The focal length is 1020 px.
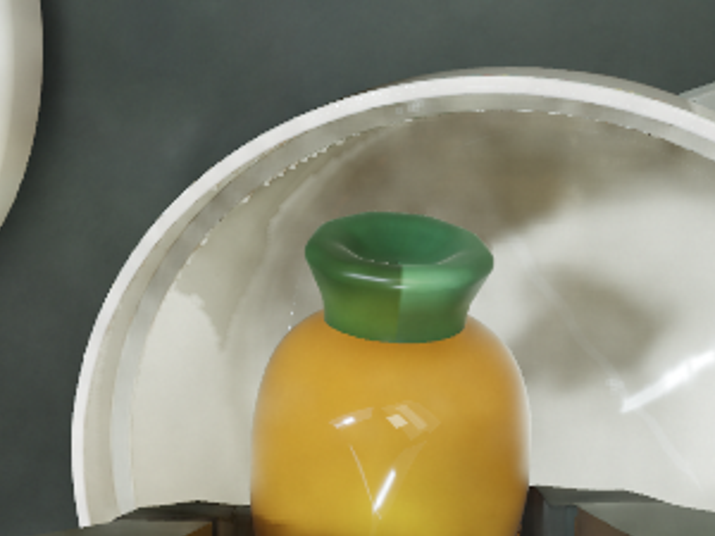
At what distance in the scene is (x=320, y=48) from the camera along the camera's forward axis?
0.571 feet

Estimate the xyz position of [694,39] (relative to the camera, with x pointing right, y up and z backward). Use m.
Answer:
(0.051, 0.034, -0.158)

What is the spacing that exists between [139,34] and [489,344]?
0.308ft

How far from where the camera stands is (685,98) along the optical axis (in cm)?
11.4

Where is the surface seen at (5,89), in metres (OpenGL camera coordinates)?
(-0.060, 0.030, -0.179)

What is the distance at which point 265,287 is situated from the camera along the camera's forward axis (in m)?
0.182

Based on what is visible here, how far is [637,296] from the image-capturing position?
167mm

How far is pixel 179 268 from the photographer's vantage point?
0.134 m

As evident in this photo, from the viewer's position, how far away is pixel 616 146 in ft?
0.532

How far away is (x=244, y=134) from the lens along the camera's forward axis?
182 mm

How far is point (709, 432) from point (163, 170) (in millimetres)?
106

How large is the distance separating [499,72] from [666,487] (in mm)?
94

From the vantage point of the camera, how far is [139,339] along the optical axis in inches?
5.47
